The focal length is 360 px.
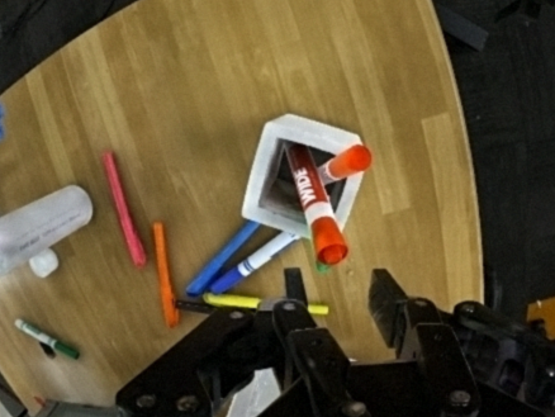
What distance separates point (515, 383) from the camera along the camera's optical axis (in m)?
0.096

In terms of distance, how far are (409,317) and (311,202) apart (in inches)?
4.44

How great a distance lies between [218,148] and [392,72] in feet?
0.564

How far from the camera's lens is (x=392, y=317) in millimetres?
131

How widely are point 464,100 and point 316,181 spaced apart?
947 millimetres

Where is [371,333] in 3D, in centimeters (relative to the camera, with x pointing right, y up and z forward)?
(10.5, -13.7, 36.6)

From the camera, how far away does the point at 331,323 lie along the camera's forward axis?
1.213ft

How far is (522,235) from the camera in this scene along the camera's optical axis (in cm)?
103.1

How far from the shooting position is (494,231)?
1.046 meters

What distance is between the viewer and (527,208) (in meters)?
1.001

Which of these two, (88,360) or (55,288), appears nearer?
(55,288)

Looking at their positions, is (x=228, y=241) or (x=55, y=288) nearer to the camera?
(x=228, y=241)

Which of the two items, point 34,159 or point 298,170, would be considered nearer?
point 298,170

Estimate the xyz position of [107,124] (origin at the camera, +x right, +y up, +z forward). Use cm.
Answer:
(-17.7, 8.9, 33.8)

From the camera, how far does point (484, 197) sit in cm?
102.0

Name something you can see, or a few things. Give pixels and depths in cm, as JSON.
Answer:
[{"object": "pink marker", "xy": [112, 170], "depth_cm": 34.4}, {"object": "white spray can", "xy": [48, 227], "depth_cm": 29.8}, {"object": "blue marker", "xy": [252, 224], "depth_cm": 33.7}]

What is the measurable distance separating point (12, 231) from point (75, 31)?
1.154 metres

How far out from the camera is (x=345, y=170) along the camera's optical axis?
185mm
